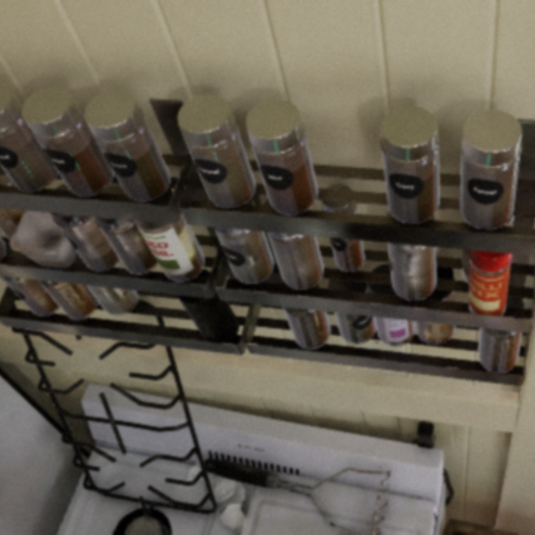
- Please estimate the real-world length of the spice jar at column 121, row 144, taking its longest visible dimension.
A. 14.9 centimetres
B. 32.3 centimetres
C. 10.1 centimetres
D. 21.9 centimetres
- C.
- Any idea how wide the spice jar at column 121, row 144 is?
A. 9.0 centimetres
B. 4.2 centimetres
- B.
